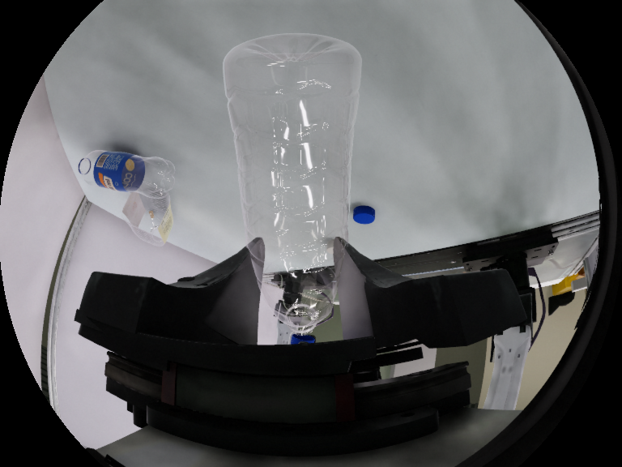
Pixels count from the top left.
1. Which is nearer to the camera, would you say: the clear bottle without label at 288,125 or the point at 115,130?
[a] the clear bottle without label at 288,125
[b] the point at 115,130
[a] the clear bottle without label at 288,125
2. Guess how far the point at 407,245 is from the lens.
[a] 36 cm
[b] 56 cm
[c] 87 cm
[a] 36 cm
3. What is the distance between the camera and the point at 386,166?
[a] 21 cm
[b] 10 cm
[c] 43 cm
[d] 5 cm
[a] 21 cm
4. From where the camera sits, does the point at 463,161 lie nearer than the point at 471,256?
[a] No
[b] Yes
[b] Yes
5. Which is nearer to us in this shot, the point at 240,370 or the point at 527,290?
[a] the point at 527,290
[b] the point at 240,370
[b] the point at 240,370
